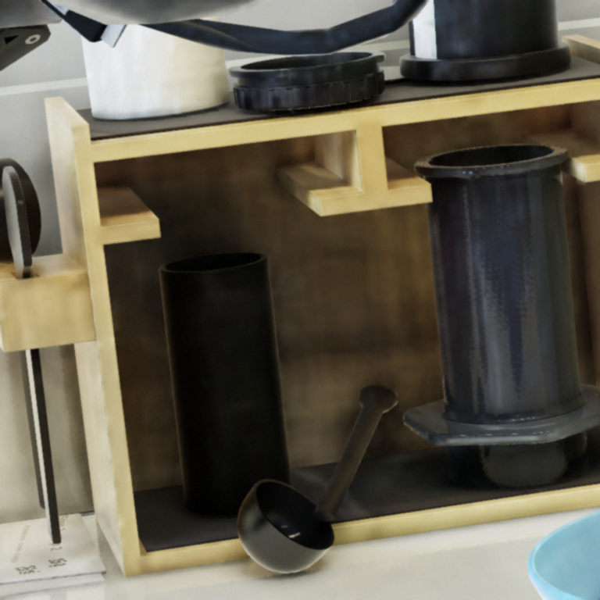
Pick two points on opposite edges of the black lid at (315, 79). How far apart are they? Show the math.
True size: about 6.6 cm
Opposite edges: (233, 88), (384, 73)
Apparent size = sqrt((384 - 233)^2 + (88 - 73)^2) = 152 px
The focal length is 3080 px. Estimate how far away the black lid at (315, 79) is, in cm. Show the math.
Distance = focal length * true size / apparent size = 3080 * 6.6 / 152 = 133.7 cm
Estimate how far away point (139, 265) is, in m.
1.431
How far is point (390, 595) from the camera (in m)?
1.268
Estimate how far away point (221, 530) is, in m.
1.360
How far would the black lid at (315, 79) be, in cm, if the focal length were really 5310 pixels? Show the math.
Distance = focal length * true size / apparent size = 5310 * 6.6 / 152 = 230.6 cm
